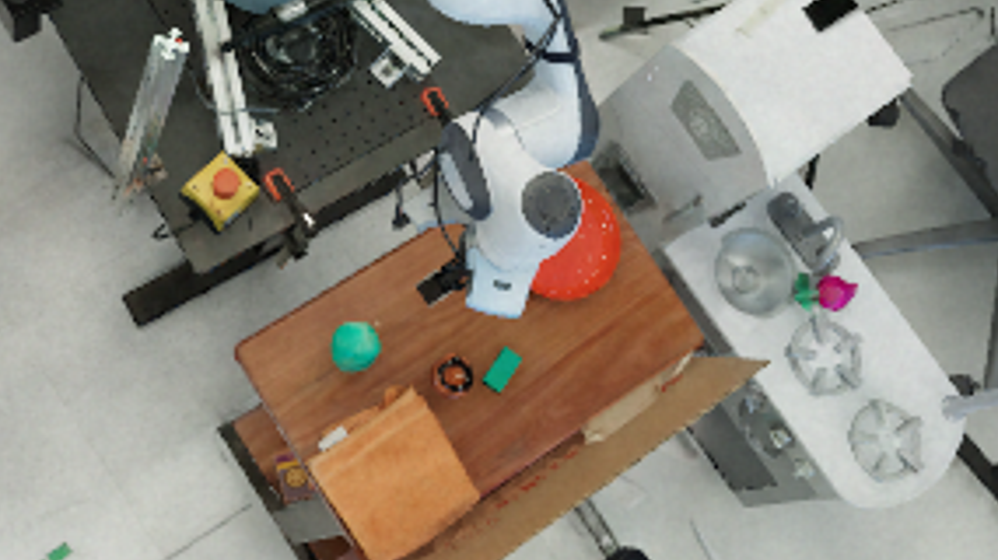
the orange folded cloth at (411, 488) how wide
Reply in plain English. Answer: About 0.17 m, judging by the image.
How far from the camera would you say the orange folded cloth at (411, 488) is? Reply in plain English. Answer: Around 1.85 m.
